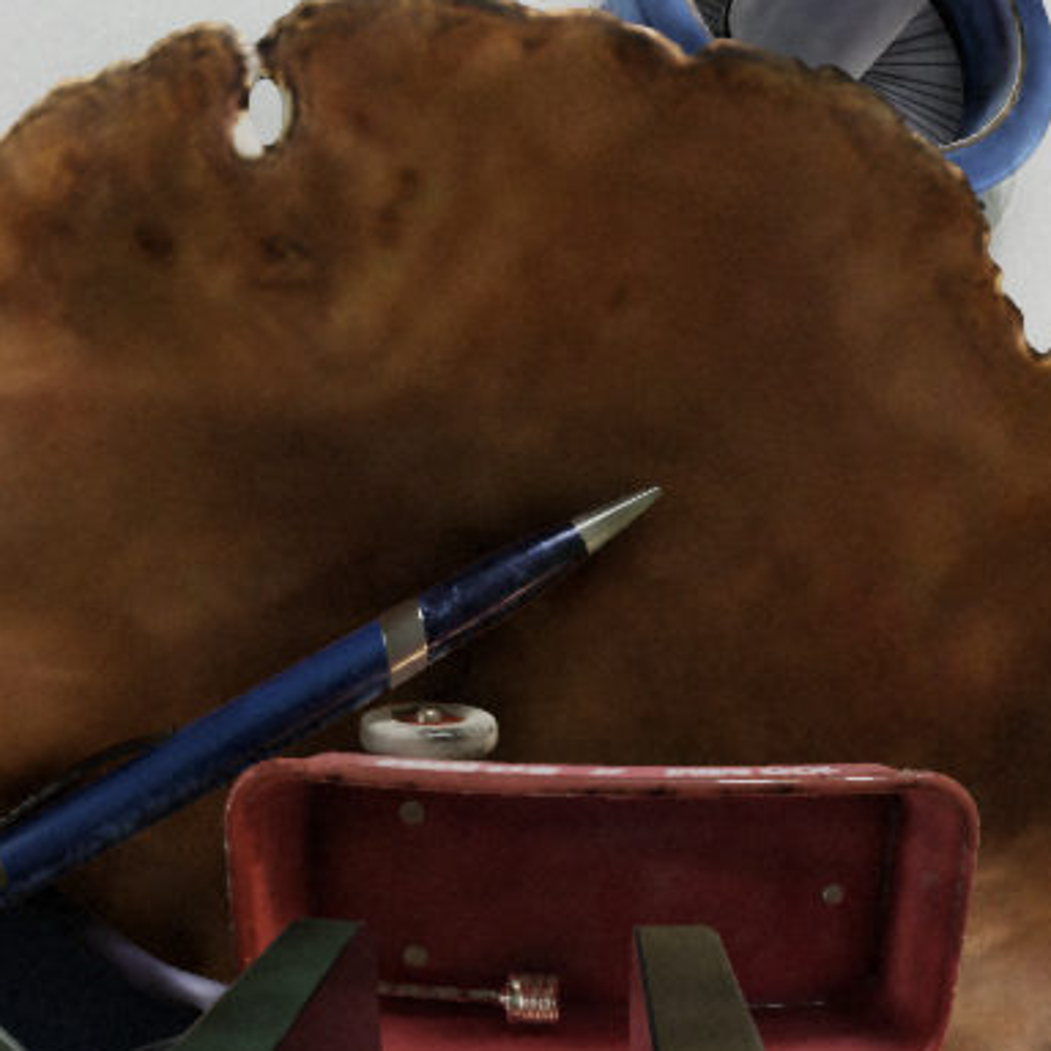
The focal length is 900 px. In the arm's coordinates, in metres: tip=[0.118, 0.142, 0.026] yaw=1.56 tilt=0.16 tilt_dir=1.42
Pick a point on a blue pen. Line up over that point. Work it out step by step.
Blue pen: pixel (99, 822)
Going straight down, the gripper lands at: (478, 828)
Gap right in the image ≈ -0.058 m
Gap up in the image ≈ -0.001 m
Image right, in the arm's axes = (cos(yaw), sin(yaw)) = (cos(1.56), sin(1.56)) = (0.011, 1.000)
Image up, in the arm's axes = (-sin(yaw), cos(yaw)) = (-1.000, 0.011)
Move = gap right * image right + gap up * image up = -0.058 * (0.011, 1.000) + (-0.001) * (-1.000, 0.011) = (0.000, -0.058) m
Target = tip + move = (0.118, 0.142) + (0.000, -0.058) = (0.118, 0.084) m
Distance to move = sqrt(0.000^2 + (-0.058)^2) = 0.058 m
Lined up before moving (within 0.02 m)? 0.058 >= 0.02, so no
